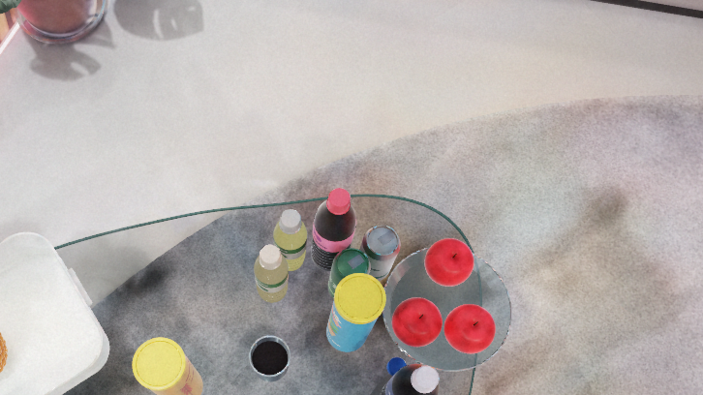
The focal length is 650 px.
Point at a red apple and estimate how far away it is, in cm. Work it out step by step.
Position in the image: (458, 257)
Edges: (431, 245), (466, 279)
Apparent size = √((466 - 431)² + (279 - 245)²) = 49 px
Physical size ≈ 7.5 cm
Depth = focal length × physical size / apparent size = 650 × 7.5 / 49 = 99.5 cm
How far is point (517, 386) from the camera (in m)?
1.396
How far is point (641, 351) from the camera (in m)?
1.420
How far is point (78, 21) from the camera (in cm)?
165.0
